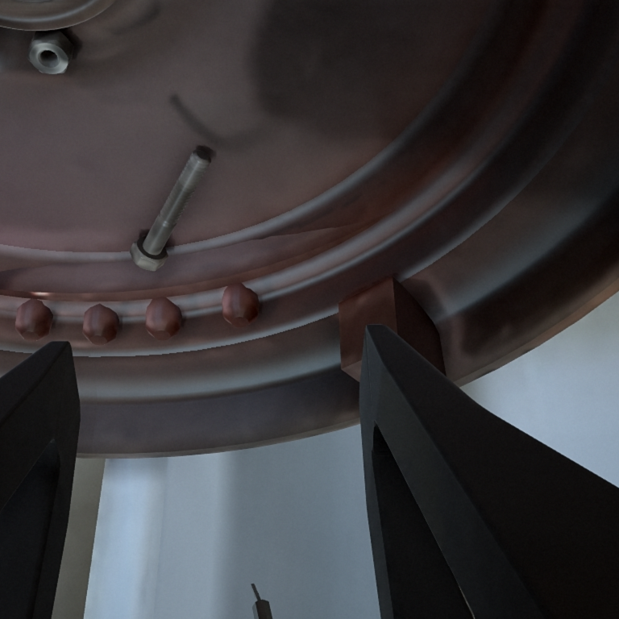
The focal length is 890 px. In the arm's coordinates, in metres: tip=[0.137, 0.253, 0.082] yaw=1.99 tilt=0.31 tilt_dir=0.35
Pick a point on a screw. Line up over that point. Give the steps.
Screw: pixel (146, 253)
Where the gripper would land: (233, 71)
Offset right in the image ≈ -0.021 m
Offset up in the image ≈ -0.042 m
Image right, in the arm's axes = (cos(yaw), sin(yaw)) = (cos(1.99), sin(1.99)) = (-0.407, 0.913)
Image up, in the arm's axes = (-sin(yaw), cos(yaw)) = (-0.913, -0.407)
Move = offset right · image right + offset up · image up = -0.021 · (-0.407, 0.913) + (-0.042) · (-0.913, -0.407) = (0.047, -0.002) m
Target = tip + move = (0.137, 0.253) + (0.047, -0.002) = (0.184, 0.251) m
Length of the move = √(0.047² + (-0.002)²) = 0.047 m
Lined up before moving (within 0.02 m)? 0.047 ≥ 0.02, so no
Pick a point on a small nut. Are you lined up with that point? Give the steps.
Small nut: pixel (49, 64)
Where the gripper would land: (233, 71)
Offset right in the image ≈ -0.034 m
Offset up in the image ≈ 0.004 m
Image right, in the arm's axes = (cos(yaw), sin(yaw)) = (cos(1.99), sin(1.99)) = (-0.407, 0.913)
Image up, in the arm's axes = (-sin(yaw), cos(yaw)) = (-0.913, -0.407)
Move = offset right · image right + offset up · image up = -0.034 · (-0.407, 0.913) + 0.004 · (-0.913, -0.407) = (0.010, -0.033) m
Target = tip + move = (0.137, 0.253) + (0.010, -0.033) = (0.147, 0.220) m
Length of the move = √(0.010² + (-0.033)²) = 0.034 m
Lined up (within 0.02 m)? 0.034 ≥ 0.02, so no
